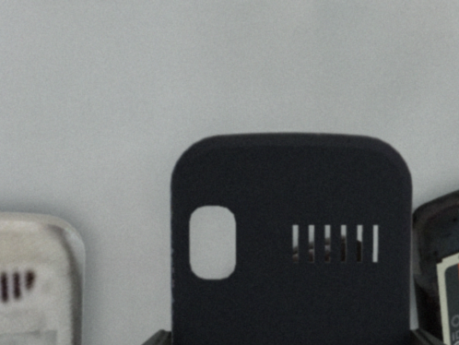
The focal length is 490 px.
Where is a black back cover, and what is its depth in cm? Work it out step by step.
Pixel: (308, 189)
Endpoints: (170, 250), (411, 250)
Size in pixels = 411 - 170 = 241 px
Real size ~ 5.1 cm
Distance = focal length * real size / size in pixels = 490 * 5.1 / 241 = 10.4 cm
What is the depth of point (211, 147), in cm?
10.3
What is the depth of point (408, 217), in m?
0.105
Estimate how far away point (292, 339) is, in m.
0.105
